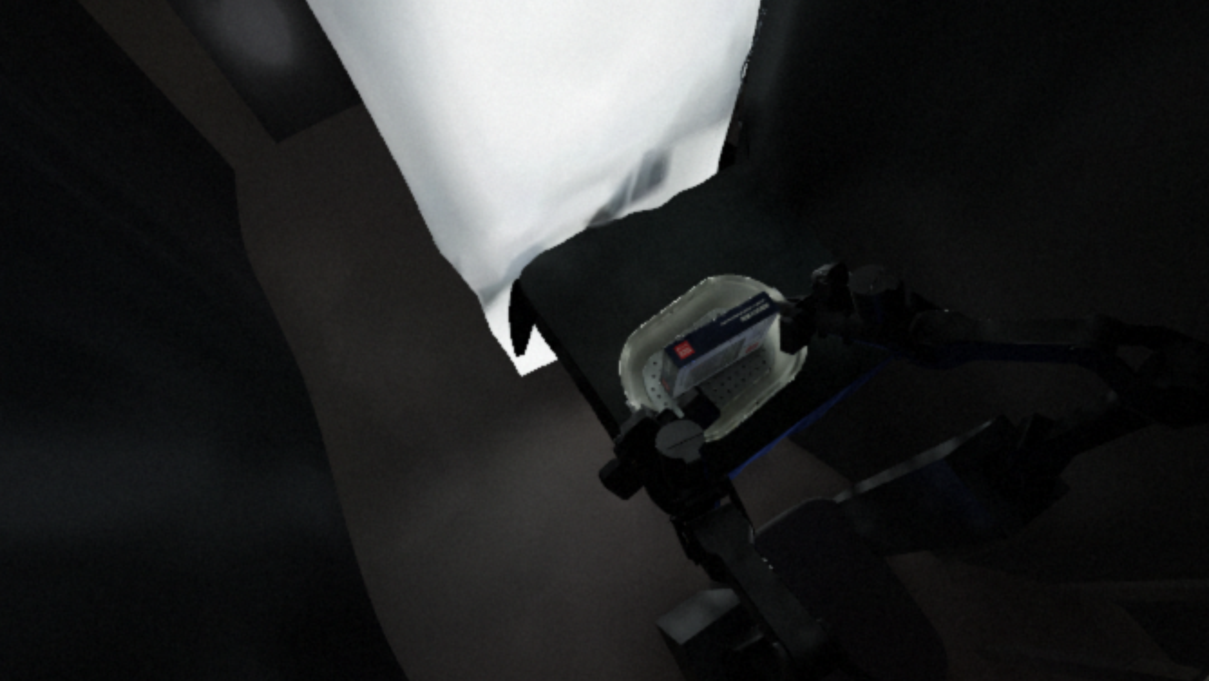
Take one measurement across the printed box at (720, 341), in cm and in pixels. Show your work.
Physical size ≈ 21.1 cm
Endpoints: (658, 379), (778, 307)
Apparent size = sqrt((778 - 658)^2 + (379 - 307)^2) = 140 px
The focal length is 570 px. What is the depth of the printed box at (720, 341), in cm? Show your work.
Distance = focal length * physical size / apparent size = 570 * 21.1 / 140 = 85.9 cm
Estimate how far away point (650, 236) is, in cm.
109.0
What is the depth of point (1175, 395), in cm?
56.7
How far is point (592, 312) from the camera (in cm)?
101.6
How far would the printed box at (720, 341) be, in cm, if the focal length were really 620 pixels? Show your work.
Distance = focal length * physical size / apparent size = 620 * 21.1 / 140 = 93.4 cm
